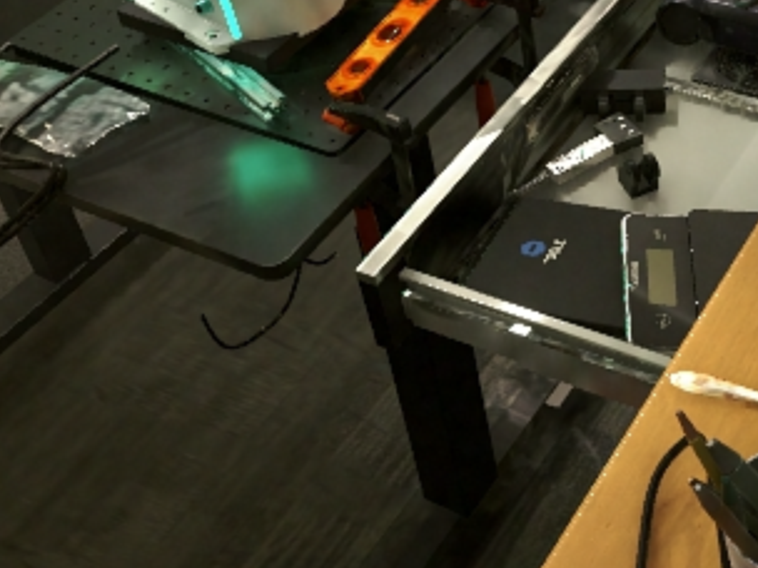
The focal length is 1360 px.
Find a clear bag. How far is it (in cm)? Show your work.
Position in the image: (73, 120)
Opposite edges: (32, 143), (121, 91)
Size in pixels = √((121 − 32)² + (143 − 91)²) = 103 px
Physical size ≈ 10.0 cm
Depth = focal length × physical size ÷ size in pixels = 1360 × 10.0 ÷ 103 = 132.0 cm
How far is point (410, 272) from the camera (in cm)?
107.3
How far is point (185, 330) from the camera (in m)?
2.247
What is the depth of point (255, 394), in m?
2.126
